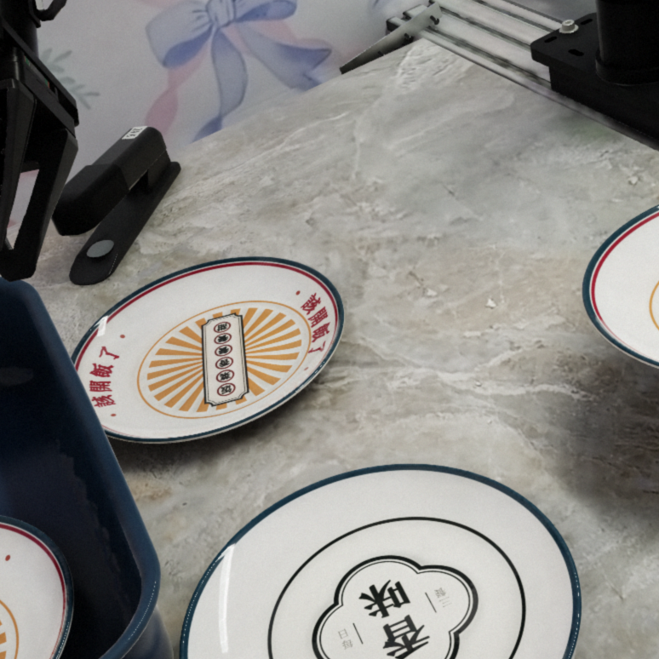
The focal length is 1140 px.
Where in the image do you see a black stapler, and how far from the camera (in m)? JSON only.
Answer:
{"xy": [131, 186], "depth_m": 0.870}

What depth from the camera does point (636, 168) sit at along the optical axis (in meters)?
0.784

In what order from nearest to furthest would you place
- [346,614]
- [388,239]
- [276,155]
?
[346,614] < [388,239] < [276,155]

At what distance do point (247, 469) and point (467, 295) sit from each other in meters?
0.184

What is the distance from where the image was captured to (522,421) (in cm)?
61.2

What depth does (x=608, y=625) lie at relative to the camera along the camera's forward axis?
1.628ft

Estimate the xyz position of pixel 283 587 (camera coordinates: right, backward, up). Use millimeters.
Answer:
(-22, -532, -122)

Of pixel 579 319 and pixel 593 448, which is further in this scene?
pixel 579 319

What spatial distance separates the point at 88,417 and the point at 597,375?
27.6cm

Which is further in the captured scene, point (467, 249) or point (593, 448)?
point (467, 249)

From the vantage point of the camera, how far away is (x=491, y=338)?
67.5cm

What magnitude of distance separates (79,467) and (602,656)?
321 mm

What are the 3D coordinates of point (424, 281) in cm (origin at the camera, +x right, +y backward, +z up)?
(6.2, -73.7, 3.1)

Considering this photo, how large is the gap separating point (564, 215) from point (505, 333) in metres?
0.125

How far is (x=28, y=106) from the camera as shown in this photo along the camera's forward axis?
21.65 inches

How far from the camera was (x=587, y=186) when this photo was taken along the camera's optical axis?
0.781 metres

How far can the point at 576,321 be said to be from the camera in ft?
2.193

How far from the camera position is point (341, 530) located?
551mm
